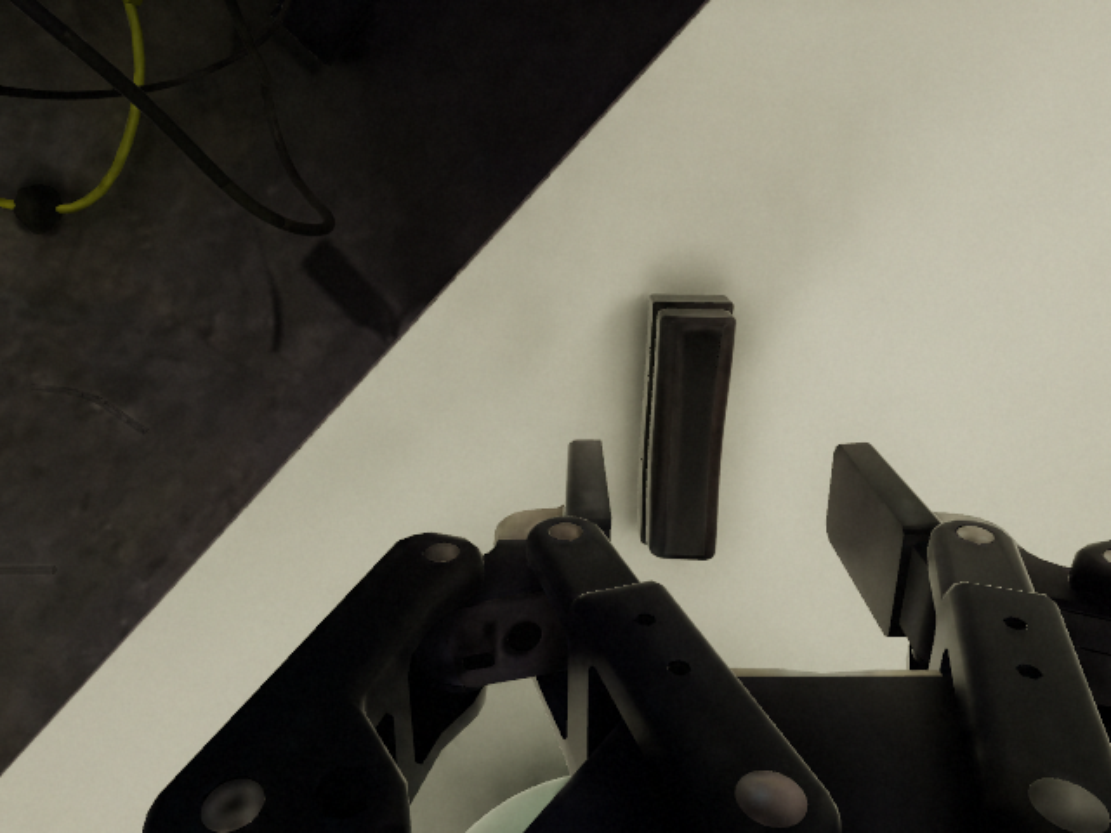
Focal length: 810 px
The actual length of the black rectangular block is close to seven centimetres.
